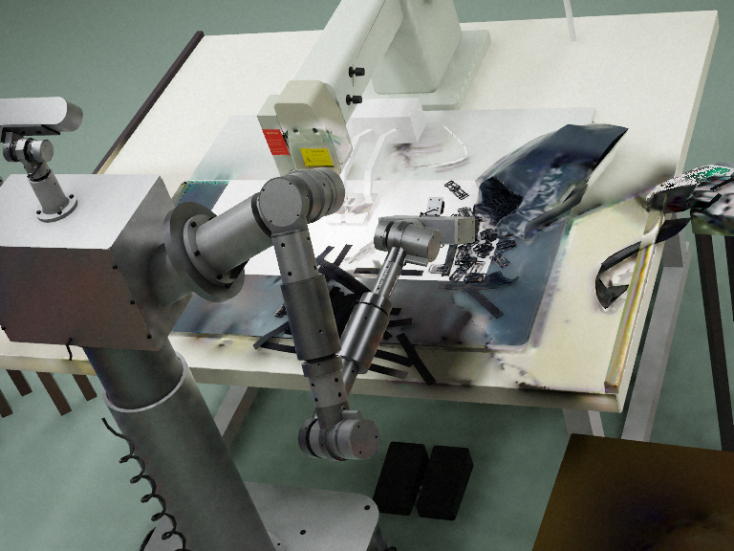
Question: Which is at a greater distance from the camera, pixel 459,82 or pixel 670,484?
Answer: Pixel 459,82.

Question: How far back from the lens is pixel 7,114 in m?
Answer: 2.0 m.

Question: Estimate the distance that separates pixel 670,484 and pixel 568,189. I need it in m.
Answer: 0.6 m.

Question: Is pixel 303,113 nearer than 5 m to the camera or not?
Answer: Yes.

